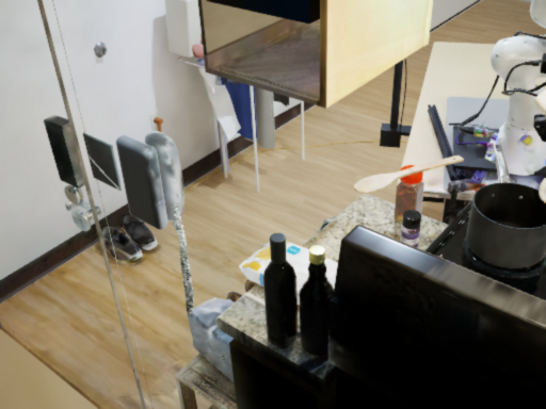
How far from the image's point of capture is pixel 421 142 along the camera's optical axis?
6.707ft

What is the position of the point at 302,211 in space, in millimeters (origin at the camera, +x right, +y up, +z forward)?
(148, -35, 3109)

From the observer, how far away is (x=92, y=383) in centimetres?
227.5

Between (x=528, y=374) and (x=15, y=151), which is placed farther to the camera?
(x=15, y=151)

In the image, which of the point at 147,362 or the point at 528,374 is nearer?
the point at 528,374

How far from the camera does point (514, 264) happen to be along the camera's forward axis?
132.0 cm

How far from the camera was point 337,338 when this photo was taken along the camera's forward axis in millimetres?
1116

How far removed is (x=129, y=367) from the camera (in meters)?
2.329

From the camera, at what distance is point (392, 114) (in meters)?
2.129

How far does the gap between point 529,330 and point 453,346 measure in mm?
140

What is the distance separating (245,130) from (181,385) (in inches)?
64.66

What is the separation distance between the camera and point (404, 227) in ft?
4.764

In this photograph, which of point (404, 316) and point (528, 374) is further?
point (404, 316)

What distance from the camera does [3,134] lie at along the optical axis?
2.390 metres

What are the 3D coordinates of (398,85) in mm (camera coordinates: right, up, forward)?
(420, 398, 2063)

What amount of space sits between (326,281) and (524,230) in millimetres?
436

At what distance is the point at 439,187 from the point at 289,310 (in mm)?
808
